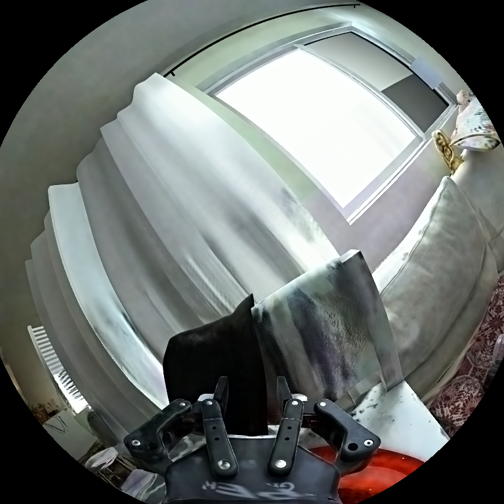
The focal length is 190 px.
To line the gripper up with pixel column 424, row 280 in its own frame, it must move 7 cm up.
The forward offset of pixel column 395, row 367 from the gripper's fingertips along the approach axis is 4 cm.
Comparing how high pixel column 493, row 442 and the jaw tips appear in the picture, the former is lower.
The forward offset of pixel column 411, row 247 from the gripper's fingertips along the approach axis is 17 cm.
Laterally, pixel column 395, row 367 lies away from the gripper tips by 21 cm to the right.
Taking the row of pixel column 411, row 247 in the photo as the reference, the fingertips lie below it.
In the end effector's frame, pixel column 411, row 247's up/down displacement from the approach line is 15 cm up.
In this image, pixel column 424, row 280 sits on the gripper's right.
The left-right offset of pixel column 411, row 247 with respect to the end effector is 37 cm to the right.
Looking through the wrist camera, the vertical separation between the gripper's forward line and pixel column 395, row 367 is 4 cm down.
